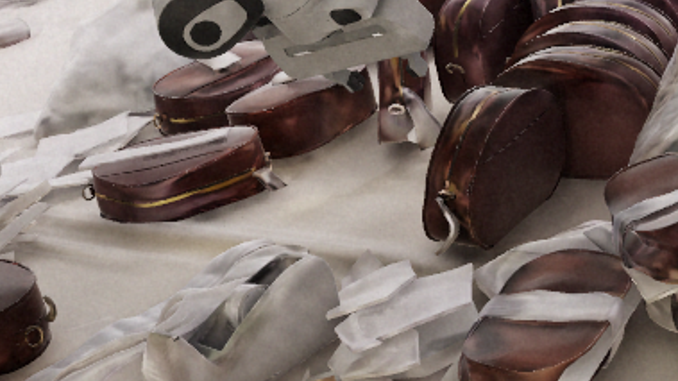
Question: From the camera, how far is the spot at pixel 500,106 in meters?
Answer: Roughly 1.81 m.

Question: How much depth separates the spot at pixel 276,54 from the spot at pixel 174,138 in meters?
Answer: by 0.42 m

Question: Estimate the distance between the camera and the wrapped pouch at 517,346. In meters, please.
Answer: Roughly 1.46 m from the viewpoint.

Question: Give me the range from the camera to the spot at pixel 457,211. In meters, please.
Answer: It's 1.77 m away.

